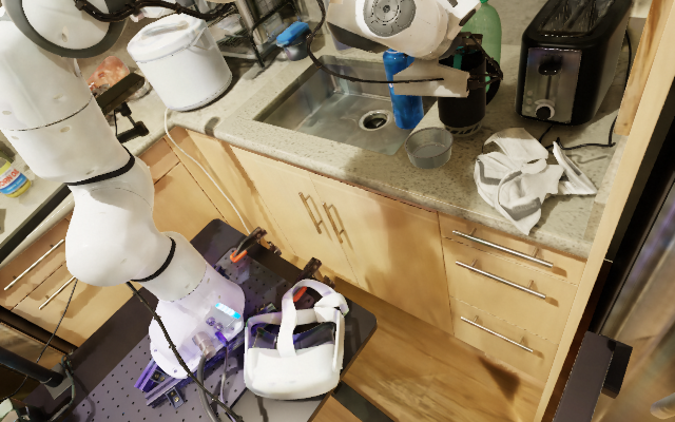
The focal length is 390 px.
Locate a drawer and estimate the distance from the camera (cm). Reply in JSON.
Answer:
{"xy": [474, 320], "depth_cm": 114.0}

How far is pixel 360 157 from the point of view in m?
0.972

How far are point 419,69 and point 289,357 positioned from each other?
55.8cm

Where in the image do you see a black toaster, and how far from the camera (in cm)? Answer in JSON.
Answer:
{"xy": [582, 33], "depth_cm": 73.2}

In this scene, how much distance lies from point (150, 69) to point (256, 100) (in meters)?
0.350

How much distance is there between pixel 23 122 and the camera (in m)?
0.449

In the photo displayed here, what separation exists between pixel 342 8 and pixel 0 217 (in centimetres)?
133.3

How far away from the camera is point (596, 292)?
57.60 inches

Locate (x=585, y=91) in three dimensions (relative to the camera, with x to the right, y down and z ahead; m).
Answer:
(0.491, -0.237, 0.774)

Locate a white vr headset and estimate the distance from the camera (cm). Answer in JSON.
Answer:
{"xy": [313, 362], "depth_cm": 68.8}

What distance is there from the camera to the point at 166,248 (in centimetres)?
64.6

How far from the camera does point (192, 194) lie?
1573 mm

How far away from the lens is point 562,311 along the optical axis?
88.2 cm

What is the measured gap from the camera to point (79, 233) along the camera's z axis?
53.5 cm

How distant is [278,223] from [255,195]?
0.515 feet

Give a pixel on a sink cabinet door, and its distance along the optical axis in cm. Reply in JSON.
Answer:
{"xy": [396, 249], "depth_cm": 115.2}

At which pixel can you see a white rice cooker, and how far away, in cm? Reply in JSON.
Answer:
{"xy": [184, 69], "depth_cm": 126.8}

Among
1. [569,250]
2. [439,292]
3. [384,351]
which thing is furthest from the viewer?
[384,351]

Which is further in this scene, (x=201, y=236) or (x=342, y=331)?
(x=201, y=236)

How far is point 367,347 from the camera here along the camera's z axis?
1.566 metres

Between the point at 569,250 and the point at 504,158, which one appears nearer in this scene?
the point at 569,250

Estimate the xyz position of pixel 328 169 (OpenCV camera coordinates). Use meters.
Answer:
(-0.023, -0.105, 0.985)
